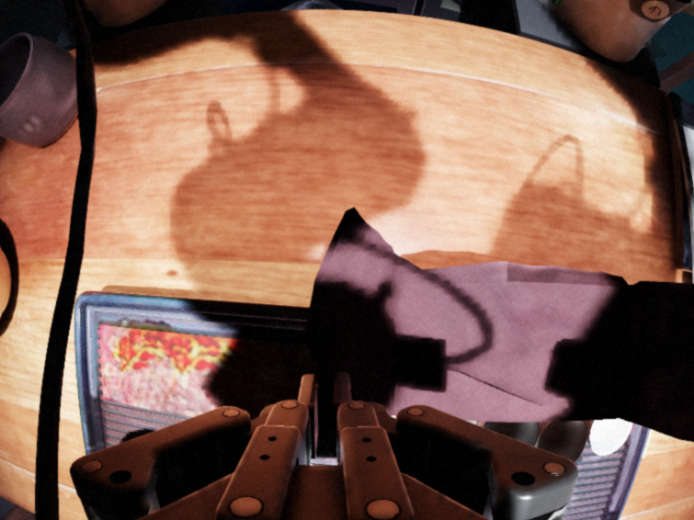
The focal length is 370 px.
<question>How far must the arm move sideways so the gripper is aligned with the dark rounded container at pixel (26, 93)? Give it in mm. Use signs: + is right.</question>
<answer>-320</answer>
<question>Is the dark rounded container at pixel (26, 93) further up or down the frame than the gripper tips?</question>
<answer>up</answer>
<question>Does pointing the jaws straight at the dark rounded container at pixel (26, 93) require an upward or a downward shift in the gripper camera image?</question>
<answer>up</answer>
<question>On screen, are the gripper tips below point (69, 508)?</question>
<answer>no</answer>
